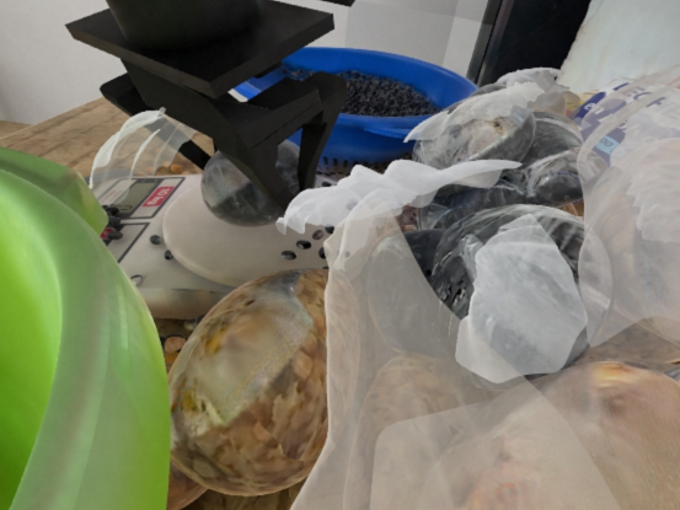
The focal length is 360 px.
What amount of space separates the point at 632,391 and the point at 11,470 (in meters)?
0.230

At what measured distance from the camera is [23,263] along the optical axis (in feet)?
0.327

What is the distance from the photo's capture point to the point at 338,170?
1.108ft

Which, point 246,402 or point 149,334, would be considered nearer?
point 149,334

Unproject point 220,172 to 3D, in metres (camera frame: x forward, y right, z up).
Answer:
(0.196, -0.064, 0.044)

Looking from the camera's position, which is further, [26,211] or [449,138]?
[449,138]

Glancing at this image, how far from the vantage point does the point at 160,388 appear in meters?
0.075

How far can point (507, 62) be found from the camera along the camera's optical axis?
5.224 feet

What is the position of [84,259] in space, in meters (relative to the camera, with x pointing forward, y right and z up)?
(0.077, -0.052, -0.001)

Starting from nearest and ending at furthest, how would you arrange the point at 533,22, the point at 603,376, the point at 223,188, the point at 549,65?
the point at 603,376 → the point at 223,188 → the point at 533,22 → the point at 549,65

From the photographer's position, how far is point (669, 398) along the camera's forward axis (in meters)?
0.109

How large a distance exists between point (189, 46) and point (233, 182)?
0.068 meters

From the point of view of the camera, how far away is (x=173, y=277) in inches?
8.68

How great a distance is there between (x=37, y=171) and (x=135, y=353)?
0.264 ft

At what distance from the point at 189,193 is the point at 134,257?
2.66 inches

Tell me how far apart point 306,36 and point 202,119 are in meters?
0.053

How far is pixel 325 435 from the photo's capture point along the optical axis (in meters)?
0.138

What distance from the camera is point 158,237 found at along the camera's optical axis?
24.5 cm

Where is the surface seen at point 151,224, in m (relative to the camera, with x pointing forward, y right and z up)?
(0.268, -0.135, 0.023)

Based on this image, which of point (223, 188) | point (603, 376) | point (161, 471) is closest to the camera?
point (161, 471)

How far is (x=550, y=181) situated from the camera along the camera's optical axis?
0.652 ft

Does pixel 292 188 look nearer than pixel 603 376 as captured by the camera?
No

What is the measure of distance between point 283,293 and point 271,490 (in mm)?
74
